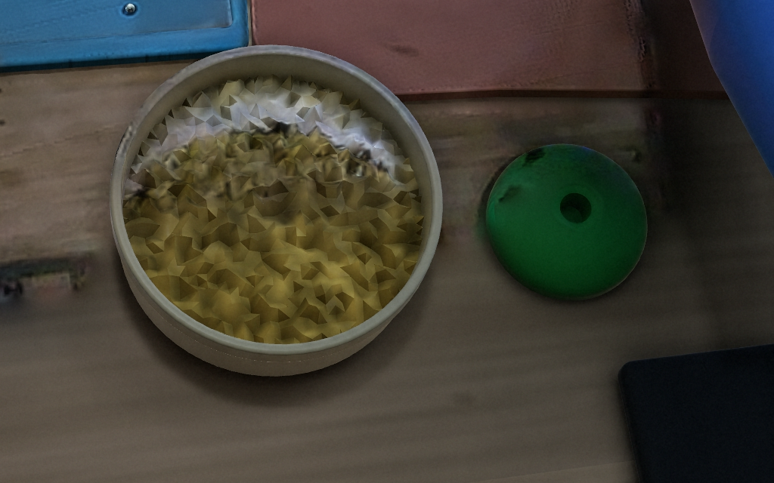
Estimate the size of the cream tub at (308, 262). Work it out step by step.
True size ≈ 7.1 cm
Opposite edges: (154, 324), (389, 89)
Size in the image = √((389 - 154)² + (324 - 89)²) = 332 px
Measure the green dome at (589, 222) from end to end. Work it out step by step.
True size ≈ 3.6 cm
Opposite edges: (486, 222), (646, 222)
Size in the image = 646 - 486 = 160 px
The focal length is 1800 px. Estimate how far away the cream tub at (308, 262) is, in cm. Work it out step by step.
Depth = focal length × true size / size in the image = 1800 × 7.1 / 332 = 38.5 cm
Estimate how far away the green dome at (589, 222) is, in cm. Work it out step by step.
Depth = focal length × true size / size in the image = 1800 × 3.6 / 160 = 40.5 cm
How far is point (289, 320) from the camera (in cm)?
37.6
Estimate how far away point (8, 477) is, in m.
0.373
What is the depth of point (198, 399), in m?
0.384
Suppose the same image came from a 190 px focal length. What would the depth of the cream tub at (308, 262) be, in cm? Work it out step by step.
Depth = focal length × true size / size in the image = 190 × 7.1 / 332 = 4.1 cm
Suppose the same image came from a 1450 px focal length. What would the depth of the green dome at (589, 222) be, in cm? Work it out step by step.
Depth = focal length × true size / size in the image = 1450 × 3.6 / 160 = 32.6 cm
